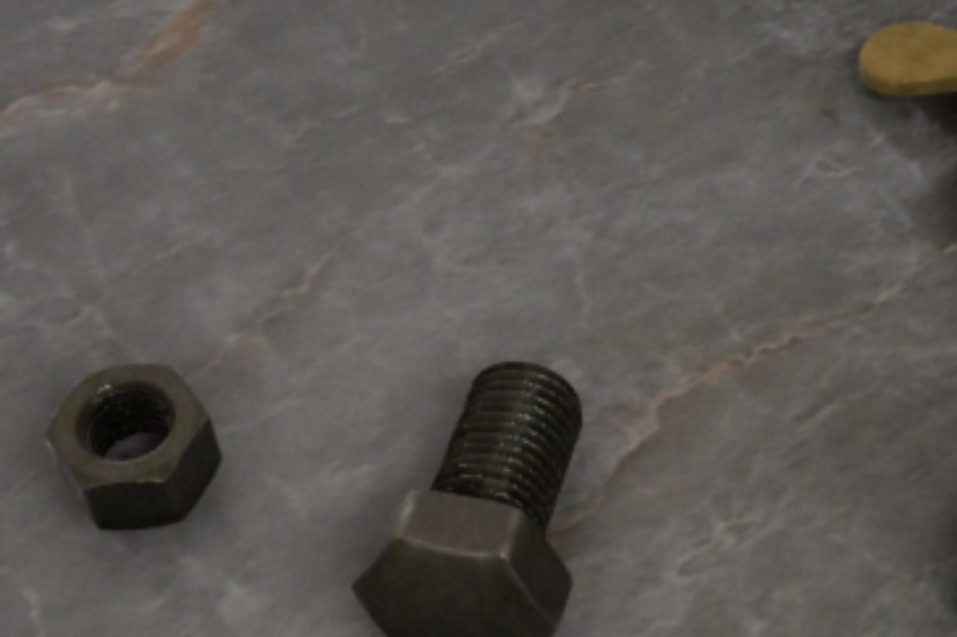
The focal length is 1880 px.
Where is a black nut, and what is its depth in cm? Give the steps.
Position in the image: (82, 433)
Edges: (86, 372), (184, 518)
Apparent size = √((184 − 86)² + (518 − 372)²) = 176 px
Physical size ≈ 2.5 cm
Distance = focal length × physical size / apparent size = 1880 × 2.5 / 176 = 26.7 cm
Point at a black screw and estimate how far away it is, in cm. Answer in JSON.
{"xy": [447, 596], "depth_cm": 23.5}
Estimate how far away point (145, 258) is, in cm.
29.5
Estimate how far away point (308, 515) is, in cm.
26.4
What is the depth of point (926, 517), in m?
0.252
